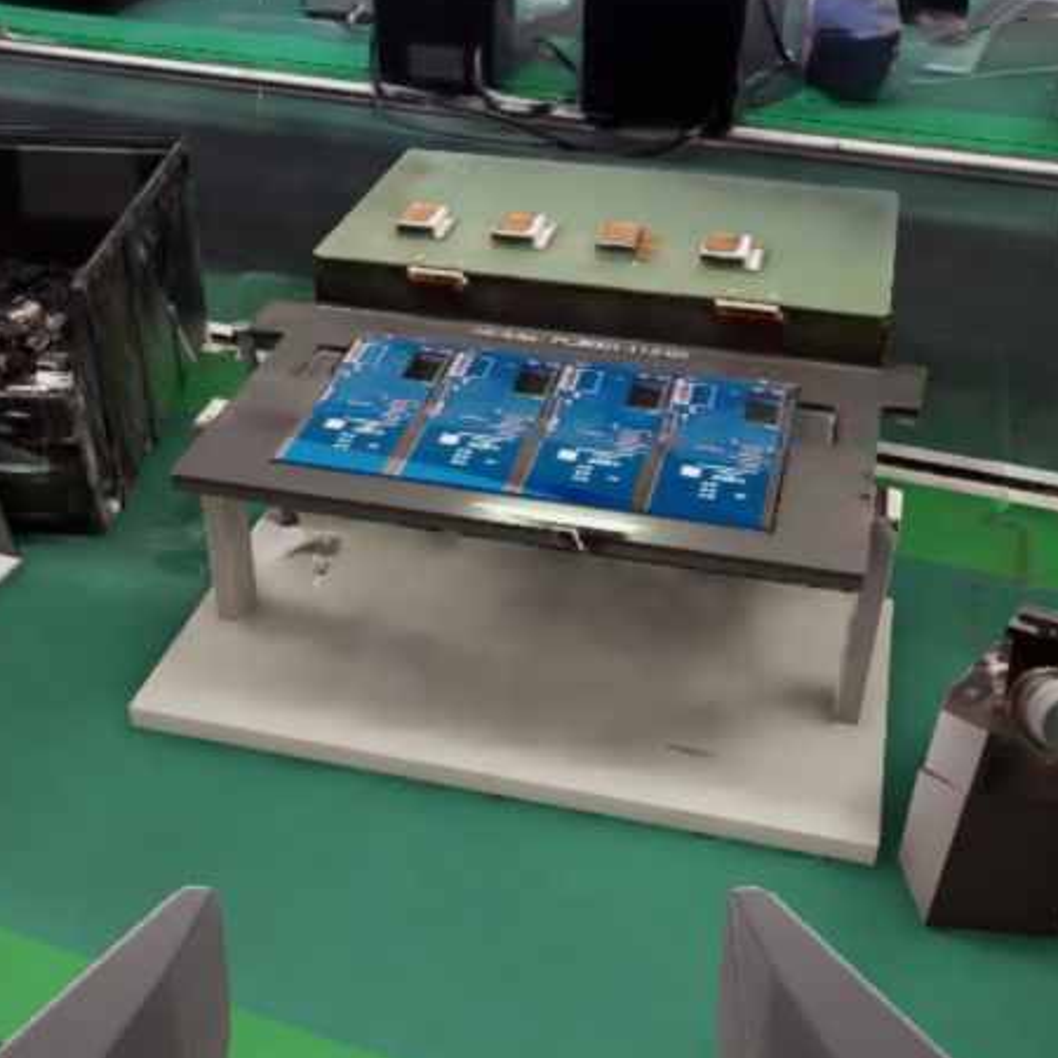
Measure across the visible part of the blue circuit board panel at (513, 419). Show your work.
Actual size ≈ 18.3 cm
Opposite edges: (318, 392), (782, 458)
Apparent size = √((782 - 318)² + (458 - 392)²) = 469 px
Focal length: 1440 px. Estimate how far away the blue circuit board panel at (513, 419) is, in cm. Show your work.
Depth = focal length × actual size / apparent size = 1440 × 18.3 / 469 = 56.2 cm
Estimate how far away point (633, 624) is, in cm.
61.8
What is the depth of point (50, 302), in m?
0.797
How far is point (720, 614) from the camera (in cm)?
62.3
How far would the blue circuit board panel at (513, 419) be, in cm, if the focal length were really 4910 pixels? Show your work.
Depth = focal length × actual size / apparent size = 4910 × 18.3 / 469 = 191.6 cm
